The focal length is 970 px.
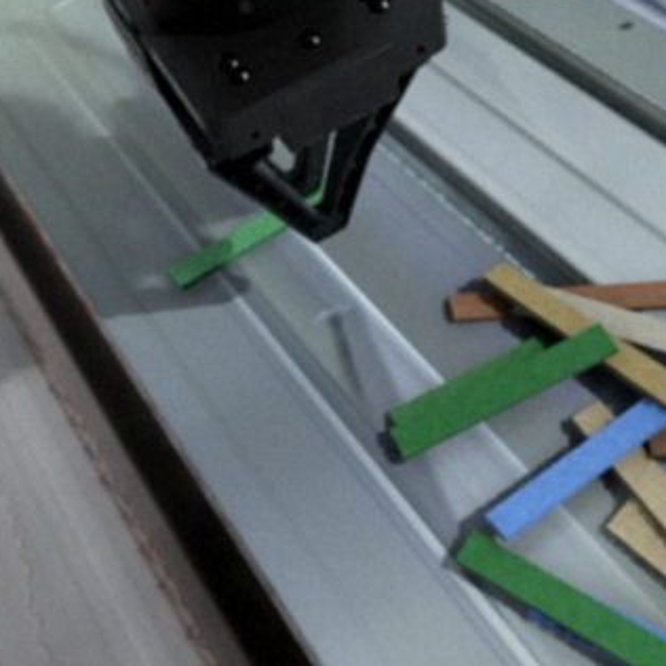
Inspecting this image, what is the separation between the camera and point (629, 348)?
1.046 feet

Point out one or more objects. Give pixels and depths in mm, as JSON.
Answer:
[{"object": "green bar", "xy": [422, 428], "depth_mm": 317}, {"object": "blue bar", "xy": [627, 433], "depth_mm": 305}]

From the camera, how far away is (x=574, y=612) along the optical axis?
0.918 feet

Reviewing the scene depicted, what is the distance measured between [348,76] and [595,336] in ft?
0.463

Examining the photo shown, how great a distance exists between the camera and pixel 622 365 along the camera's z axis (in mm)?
315

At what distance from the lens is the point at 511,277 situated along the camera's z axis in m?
0.342

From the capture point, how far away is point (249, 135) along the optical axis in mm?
218

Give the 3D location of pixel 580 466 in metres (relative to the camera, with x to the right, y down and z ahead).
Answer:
(0.074, 0.039, 0.300)

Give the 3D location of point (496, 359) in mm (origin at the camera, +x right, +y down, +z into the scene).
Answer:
(55, 8, 333)

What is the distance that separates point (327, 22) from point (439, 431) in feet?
0.471

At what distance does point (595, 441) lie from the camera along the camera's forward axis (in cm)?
30.5

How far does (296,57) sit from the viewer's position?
0.218m

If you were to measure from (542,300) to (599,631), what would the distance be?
0.108 meters

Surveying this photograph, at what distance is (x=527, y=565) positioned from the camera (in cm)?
28.9
